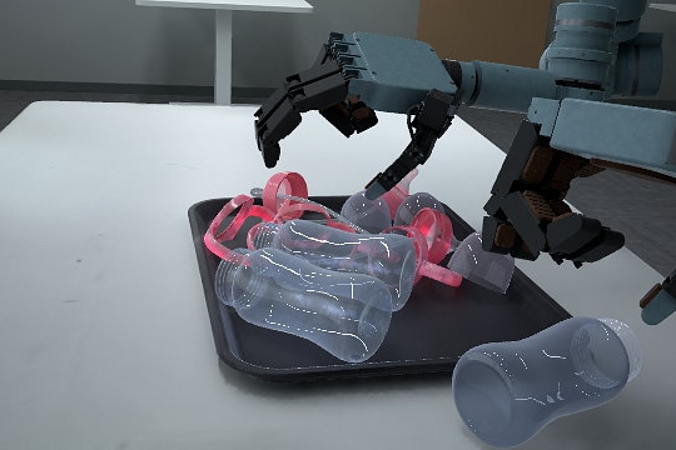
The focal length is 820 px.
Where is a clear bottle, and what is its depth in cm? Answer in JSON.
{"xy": [349, 308], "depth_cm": 60.7}
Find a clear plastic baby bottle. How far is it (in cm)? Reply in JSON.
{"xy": [527, 394], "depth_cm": 51.5}
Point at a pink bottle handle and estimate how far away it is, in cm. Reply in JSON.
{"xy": [301, 208], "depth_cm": 82.1}
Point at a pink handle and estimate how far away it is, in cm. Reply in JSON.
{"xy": [256, 210], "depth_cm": 89.1}
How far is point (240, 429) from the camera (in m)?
0.55
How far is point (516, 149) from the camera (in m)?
0.51
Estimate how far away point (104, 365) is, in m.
0.62
